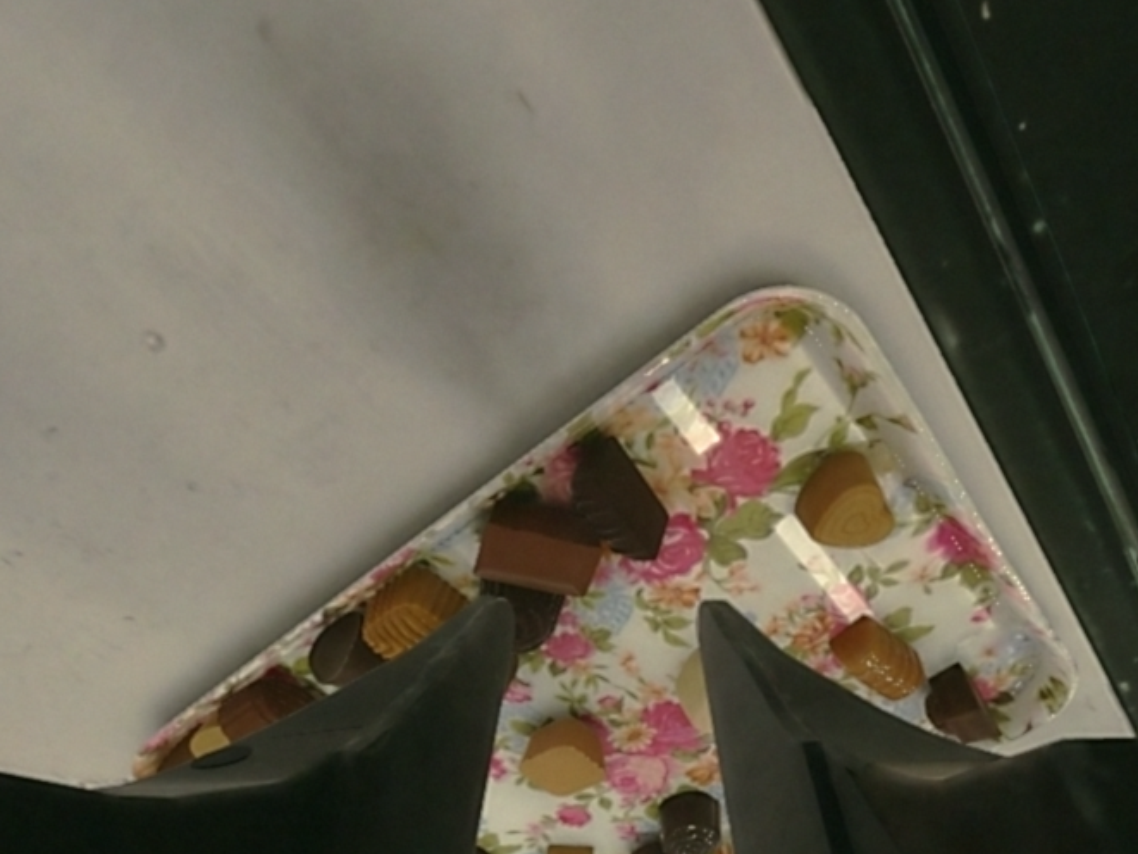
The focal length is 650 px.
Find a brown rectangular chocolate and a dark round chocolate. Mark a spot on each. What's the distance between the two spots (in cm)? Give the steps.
Brown rectangular chocolate: pixel (562, 548), depth ≈ 19.3 cm
Dark round chocolate: pixel (691, 832), depth ≈ 26.3 cm
Offset across the image ≈ 13.4 cm
Depth offset = 26.3 − 19.3 = 7.0 cm
Distance = √(offset across the image² + depth offset²) = √(13.4² + 7.0²) = 15.1 cm
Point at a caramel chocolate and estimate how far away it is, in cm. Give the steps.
Pixel: (861, 649)
Edges: (840, 630), (917, 688)
Size in the image = √((917 − 840)² + (688 − 630)²) = 96 px
Real size ≈ 3.3 cm
Depth = focal length × real size ÷ size in the image = 650 × 3.3 ÷ 96 = 22.3 cm
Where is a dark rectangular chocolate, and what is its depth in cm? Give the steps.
Pixel: (610, 477)
Edges: (584, 454), (657, 559)
Size in the image = √((657 − 584)² + (559 − 454)²) = 128 px
Real size ≈ 3.7 cm
Depth = focal length × real size ÷ size in the image = 650 × 3.7 ÷ 128 = 18.8 cm
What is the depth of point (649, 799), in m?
0.277
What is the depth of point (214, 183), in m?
0.159
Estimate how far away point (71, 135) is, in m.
0.152
